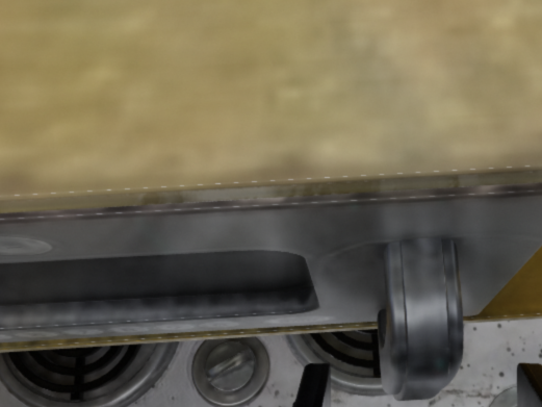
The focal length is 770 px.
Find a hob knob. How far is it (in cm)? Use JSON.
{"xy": [222, 374], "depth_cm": 51.2}
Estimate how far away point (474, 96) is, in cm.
13.9
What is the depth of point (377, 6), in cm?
14.5
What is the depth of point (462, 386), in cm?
53.0
